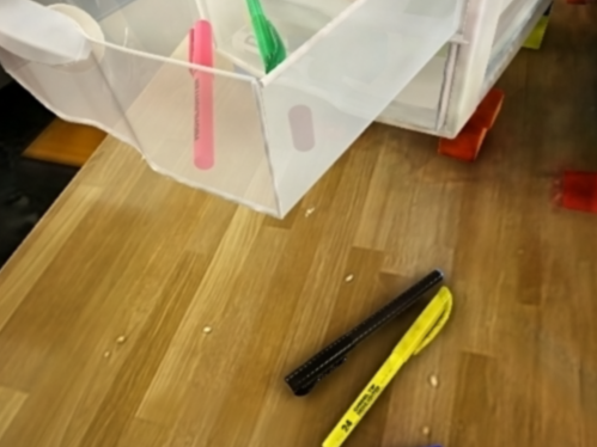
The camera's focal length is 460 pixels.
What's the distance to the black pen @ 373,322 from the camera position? Estimated at 31.9 cm.
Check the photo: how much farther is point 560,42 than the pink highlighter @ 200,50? Around 20.8 cm, I think.
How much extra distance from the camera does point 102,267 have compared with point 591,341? 9.2 cm behind.
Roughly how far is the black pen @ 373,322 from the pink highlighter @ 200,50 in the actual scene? They're about 21.2 cm apart.
